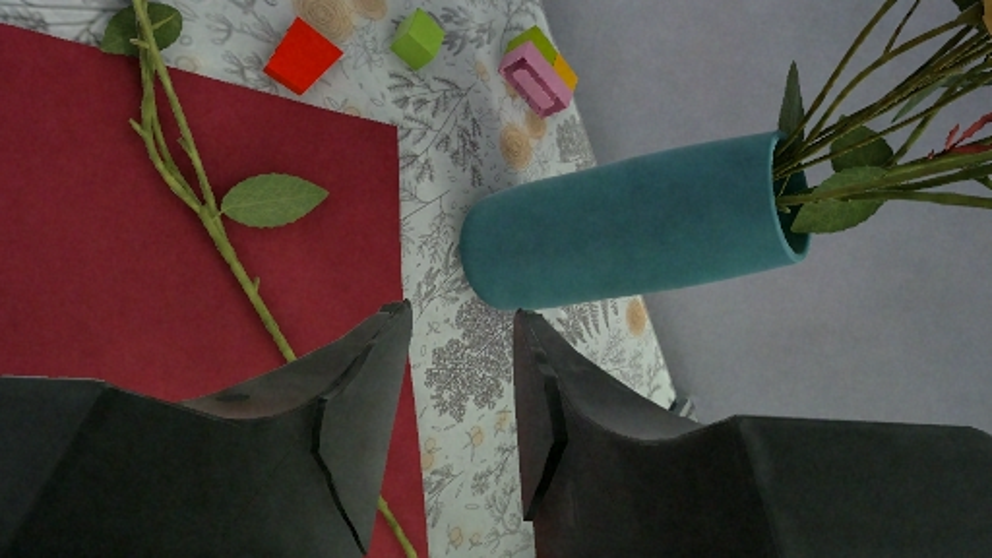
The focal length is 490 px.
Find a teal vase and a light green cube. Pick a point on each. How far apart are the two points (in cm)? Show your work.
Teal vase: at (576, 247), depth ≈ 29.8 cm
Light green cube: at (423, 43), depth ≈ 33.8 cm
Difference across the image ≈ 17.5 cm
Depth difference = 33.8 - 29.8 = 4.0 cm
Total distance = √(difference across the image² + depth difference²) = √(17.5² + 4.0²) = 18.0 cm
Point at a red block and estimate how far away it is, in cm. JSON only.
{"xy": [299, 43], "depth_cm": 29.3}
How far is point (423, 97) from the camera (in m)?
0.365
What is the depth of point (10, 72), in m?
0.208
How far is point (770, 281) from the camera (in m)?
0.490
